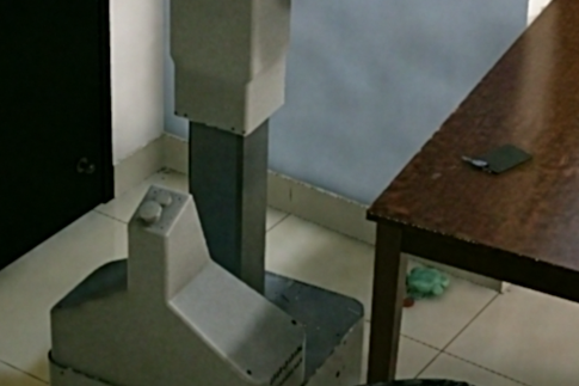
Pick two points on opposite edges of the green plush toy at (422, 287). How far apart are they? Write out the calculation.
True size ≈ 8.3 cm
Opposite edges: (408, 286), (442, 290)
Apparent size = √((442 − 408)² + (290 − 286)²) = 34 px
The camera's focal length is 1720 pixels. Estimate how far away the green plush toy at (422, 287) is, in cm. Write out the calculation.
Distance from the camera = focal length × true size ÷ apparent size = 1720 × 8.3 ÷ 34 = 419.9 cm
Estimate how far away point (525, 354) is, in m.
3.927
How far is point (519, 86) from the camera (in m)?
3.517
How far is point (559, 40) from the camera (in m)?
3.721
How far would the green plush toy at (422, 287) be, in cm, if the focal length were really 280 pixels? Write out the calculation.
Distance from the camera = focal length × true size ÷ apparent size = 280 × 8.3 ÷ 34 = 68.4 cm
